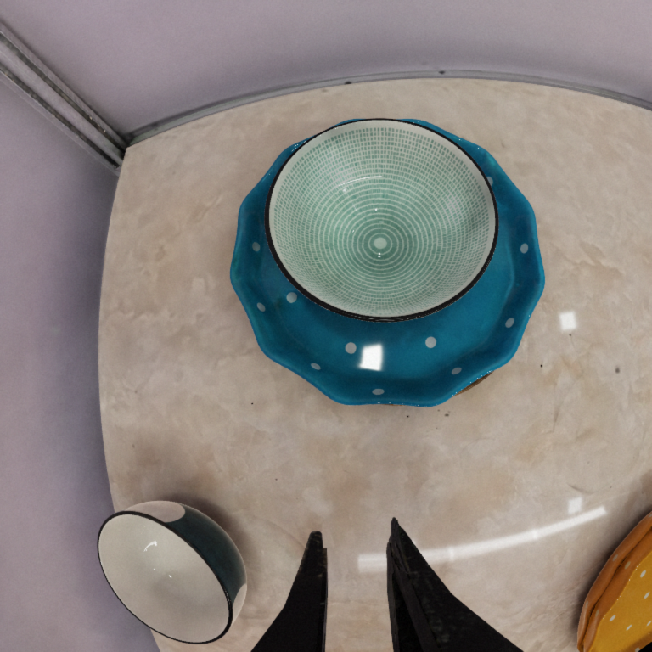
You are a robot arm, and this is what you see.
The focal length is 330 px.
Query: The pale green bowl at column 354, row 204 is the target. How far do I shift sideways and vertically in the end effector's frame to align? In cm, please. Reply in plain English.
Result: The alignment correction needed for the pale green bowl at column 354, row 204 in the gripper's frame is 0.7 centimetres right and 10.0 centimetres up.
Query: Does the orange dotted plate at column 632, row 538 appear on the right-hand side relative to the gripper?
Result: Yes.
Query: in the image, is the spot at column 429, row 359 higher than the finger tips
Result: Yes.
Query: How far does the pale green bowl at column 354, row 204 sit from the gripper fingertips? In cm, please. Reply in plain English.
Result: The gap from the gripper tips to the pale green bowl at column 354, row 204 is around 17.5 centimetres.
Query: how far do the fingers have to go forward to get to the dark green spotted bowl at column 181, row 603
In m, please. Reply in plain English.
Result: The approach depth from the fingertips to the dark green spotted bowl at column 181, row 603 is about 0.033 metres.
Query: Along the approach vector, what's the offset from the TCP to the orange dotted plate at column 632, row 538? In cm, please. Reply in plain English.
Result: The approach depth from the fingertips to the orange dotted plate at column 632, row 538 is about 1.5 centimetres.
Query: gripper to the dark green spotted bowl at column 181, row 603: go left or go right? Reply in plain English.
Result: To grasp the dark green spotted bowl at column 181, row 603, the jaws have to slide left.
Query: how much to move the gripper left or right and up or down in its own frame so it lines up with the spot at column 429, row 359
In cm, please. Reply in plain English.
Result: The alignment correction needed for the spot at column 429, row 359 in the tool frame is 5.1 centimetres right and 1.3 centimetres up.
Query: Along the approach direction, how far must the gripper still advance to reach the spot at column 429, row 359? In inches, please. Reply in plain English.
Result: The along-axis distance from the fingertips to the spot at column 429, row 359 works out to 4.2 inches.
